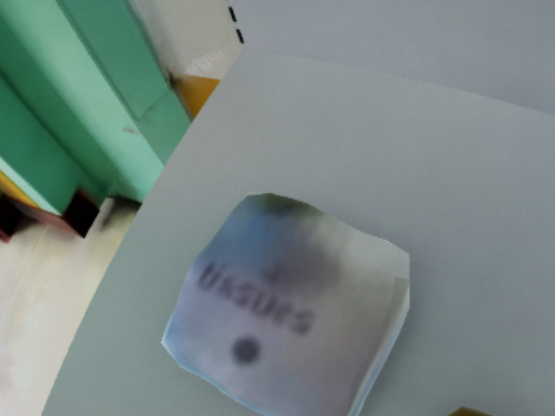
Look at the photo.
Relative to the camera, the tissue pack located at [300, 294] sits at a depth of 235mm.
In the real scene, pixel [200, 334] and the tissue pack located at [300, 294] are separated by 52mm, point to point.
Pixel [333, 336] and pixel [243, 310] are 45mm apart.
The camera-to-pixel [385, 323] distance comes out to 222mm.
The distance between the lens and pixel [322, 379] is 211mm.
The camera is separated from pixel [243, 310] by 236mm.
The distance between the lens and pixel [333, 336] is 220mm.
